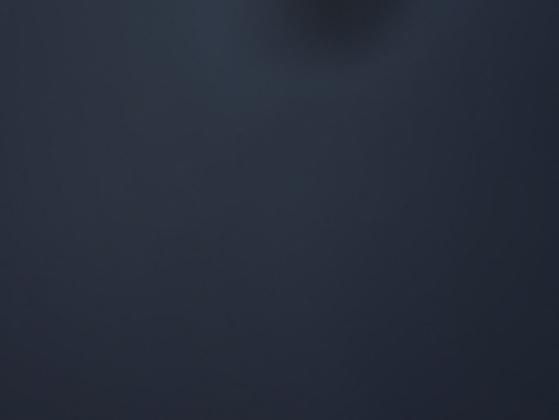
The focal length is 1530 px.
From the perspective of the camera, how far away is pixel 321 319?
4.25 inches

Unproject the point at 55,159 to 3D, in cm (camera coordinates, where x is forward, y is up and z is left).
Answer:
(11.2, 0.4, 1.6)

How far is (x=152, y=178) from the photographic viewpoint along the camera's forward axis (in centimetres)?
11.1

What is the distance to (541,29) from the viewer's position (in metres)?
0.109

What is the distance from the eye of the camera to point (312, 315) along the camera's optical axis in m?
0.108

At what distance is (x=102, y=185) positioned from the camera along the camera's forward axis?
111 mm

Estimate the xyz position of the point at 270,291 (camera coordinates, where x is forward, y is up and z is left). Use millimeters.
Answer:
(109, -6, 1)

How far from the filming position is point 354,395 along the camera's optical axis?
0.107m

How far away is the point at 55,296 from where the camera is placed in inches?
4.35

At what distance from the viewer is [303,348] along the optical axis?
0.353 feet

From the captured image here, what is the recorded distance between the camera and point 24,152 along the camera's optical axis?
0.112 meters

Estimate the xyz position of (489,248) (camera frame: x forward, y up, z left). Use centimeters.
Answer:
(10.7, -0.3, -1.5)
